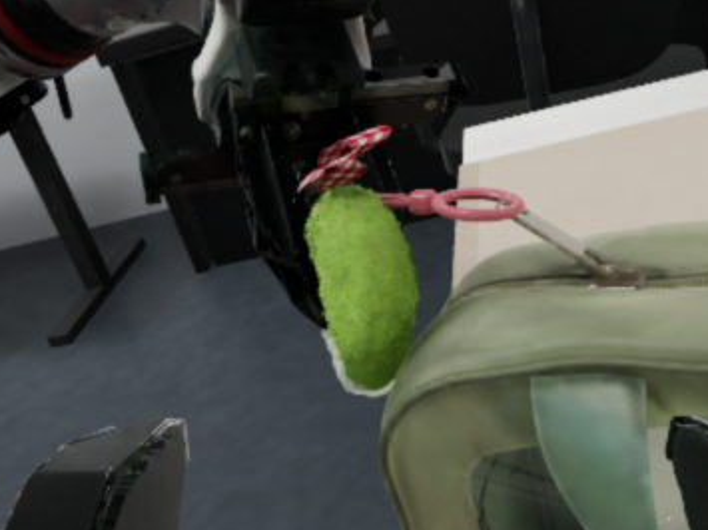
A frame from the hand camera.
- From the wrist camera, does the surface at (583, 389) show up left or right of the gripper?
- Right.
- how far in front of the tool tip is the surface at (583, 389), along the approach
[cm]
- About 7.9 centimetres.
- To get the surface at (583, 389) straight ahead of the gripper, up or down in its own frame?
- Down.
